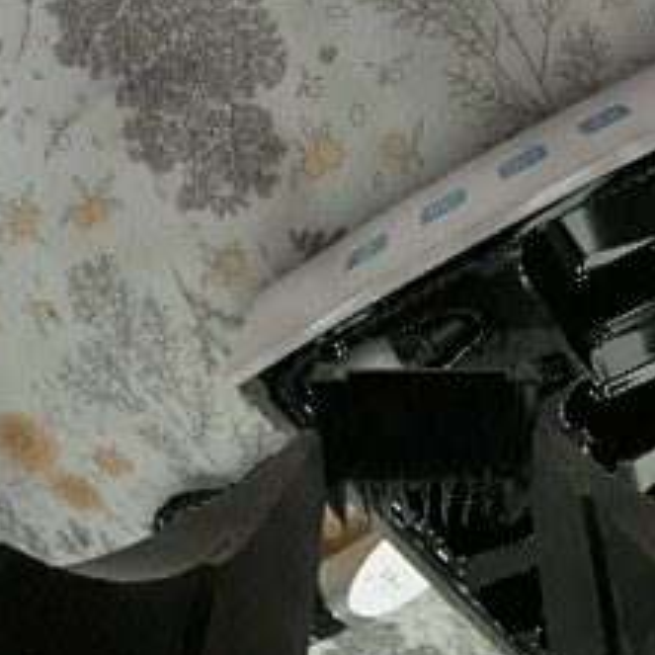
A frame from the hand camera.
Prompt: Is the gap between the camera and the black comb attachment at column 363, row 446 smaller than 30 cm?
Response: Yes.

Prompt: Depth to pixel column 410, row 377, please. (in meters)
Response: It's 0.134 m away.

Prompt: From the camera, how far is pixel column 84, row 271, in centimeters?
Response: Its depth is about 27.3 cm.

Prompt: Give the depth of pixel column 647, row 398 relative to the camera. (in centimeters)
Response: Around 23.8 cm.

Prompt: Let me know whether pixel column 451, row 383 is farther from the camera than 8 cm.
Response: Yes.

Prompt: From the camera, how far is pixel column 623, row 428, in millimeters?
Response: That's 236 mm.

